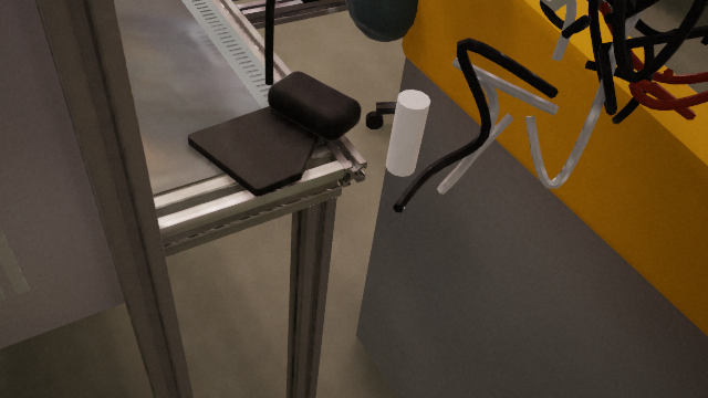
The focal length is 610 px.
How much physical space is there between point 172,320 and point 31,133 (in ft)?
0.77

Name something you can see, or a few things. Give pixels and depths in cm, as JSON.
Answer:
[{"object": "black rounded block", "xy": [323, 105], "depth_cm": 67.4}, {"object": "flat black slab", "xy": [261, 163], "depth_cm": 65.3}]

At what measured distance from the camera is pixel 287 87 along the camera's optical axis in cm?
69.0

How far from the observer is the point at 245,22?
87.7cm

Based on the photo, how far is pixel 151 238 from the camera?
508 millimetres

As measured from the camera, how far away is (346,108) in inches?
26.60

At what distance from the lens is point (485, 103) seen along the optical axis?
1.088 ft

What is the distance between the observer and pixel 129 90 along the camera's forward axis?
40.6 cm

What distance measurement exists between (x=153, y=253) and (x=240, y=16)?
48.2 centimetres

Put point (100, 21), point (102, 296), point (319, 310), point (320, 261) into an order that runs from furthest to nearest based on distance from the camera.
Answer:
1. point (319, 310)
2. point (320, 261)
3. point (102, 296)
4. point (100, 21)

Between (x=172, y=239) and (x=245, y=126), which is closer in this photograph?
(x=172, y=239)

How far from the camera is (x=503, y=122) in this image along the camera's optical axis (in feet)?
1.22

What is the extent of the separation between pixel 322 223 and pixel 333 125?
14.2cm

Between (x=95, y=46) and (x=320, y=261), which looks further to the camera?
(x=320, y=261)

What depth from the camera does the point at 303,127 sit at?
0.70 metres

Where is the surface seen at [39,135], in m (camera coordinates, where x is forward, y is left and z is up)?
(0.444, 0.229, 0.046)

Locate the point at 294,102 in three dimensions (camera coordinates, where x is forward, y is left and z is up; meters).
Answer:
(0.679, 0.066, 0.108)
